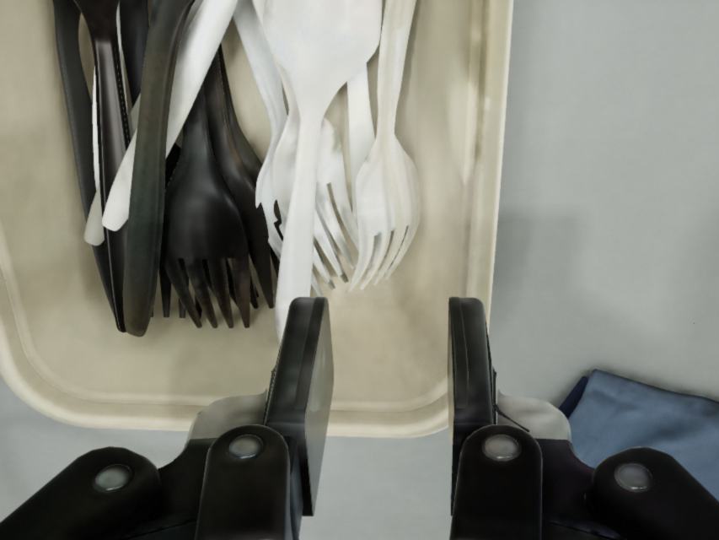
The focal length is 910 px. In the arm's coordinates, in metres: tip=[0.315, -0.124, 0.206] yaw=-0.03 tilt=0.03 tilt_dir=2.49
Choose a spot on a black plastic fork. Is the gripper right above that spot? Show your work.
Black plastic fork: pixel (193, 239)
Where the gripper would land: (413, 103)
Error right in the image ≈ -0.068 m
Error up in the image ≈ -0.035 m
Image right, in the arm's axes = (cos(yaw), sin(yaw)) = (cos(-0.03), sin(-0.03)) = (1.000, -0.030)
Image up, in the arm's axes = (-sin(yaw), cos(yaw)) = (0.030, 1.000)
Move = error right × image right + error up × image up = -0.068 × (1.000, -0.030) + (-0.035) × (0.030, 1.000) = (-0.069, -0.033) m
Target = tip + move = (0.315, -0.124) + (-0.069, -0.033) = (0.246, -0.157) m
Length of the move = √((-0.069)² + (-0.033)²) = 0.076 m
Lined up (within 0.02 m)? 0.076 ≥ 0.02, so no
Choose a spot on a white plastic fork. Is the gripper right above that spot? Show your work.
White plastic fork: pixel (380, 197)
Where the gripper would land: (413, 103)
Error right in the image ≈ -0.010 m
Error up in the image ≈ -0.024 m
Image right, in the arm's axes = (cos(yaw), sin(yaw)) = (cos(-0.03), sin(-0.03)) = (1.000, -0.030)
Image up, in the arm's axes = (-sin(yaw), cos(yaw)) = (0.030, 1.000)
Move = error right × image right + error up × image up = -0.010 × (1.000, -0.030) + (-0.024) × (0.030, 1.000) = (-0.011, -0.024) m
Target = tip + move = (0.315, -0.124) + (-0.011, -0.024) = (0.304, -0.148) m
Length of the move = √((-0.011)² + (-0.024)²) = 0.026 m
Lined up (within 0.02 m)? 0.026 ≥ 0.02, so no
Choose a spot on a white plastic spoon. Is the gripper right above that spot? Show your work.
White plastic spoon: pixel (312, 28)
Where the gripper would land: (413, 103)
Error right in the image ≈ -0.027 m
Error up in the image ≈ 0.029 m
Image right, in the arm's axes = (cos(yaw), sin(yaw)) = (cos(-0.03), sin(-0.03)) = (1.000, -0.030)
Image up, in the arm's axes = (-sin(yaw), cos(yaw)) = (0.030, 1.000)
Move = error right × image right + error up × image up = -0.027 × (1.000, -0.030) + 0.029 × (0.030, 1.000) = (-0.026, 0.030) m
Target = tip + move = (0.315, -0.124) + (-0.026, 0.030) = (0.289, -0.094) m
Length of the move = √((-0.026)² + 0.030²) = 0.040 m
Lined up (within 0.02 m)? 0.040 ≥ 0.02, so no
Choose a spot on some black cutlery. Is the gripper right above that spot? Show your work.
Black cutlery: pixel (94, 18)
Where the gripper would land: (413, 103)
Error right in the image ≈ -0.086 m
Error up in the image ≈ 0.032 m
Image right, in the arm's axes = (cos(yaw), sin(yaw)) = (cos(-0.03), sin(-0.03)) = (1.000, -0.030)
Image up, in the arm's axes = (-sin(yaw), cos(yaw)) = (0.030, 1.000)
Move = error right × image right + error up × image up = -0.086 × (1.000, -0.030) + 0.032 × (0.030, 1.000) = (-0.085, 0.035) m
Target = tip + move = (0.315, -0.124) + (-0.085, 0.035) = (0.230, -0.089) m
Length of the move = √((-0.085)² + 0.035²) = 0.092 m
Lined up (within 0.02 m)? 0.092 ≥ 0.02, so no
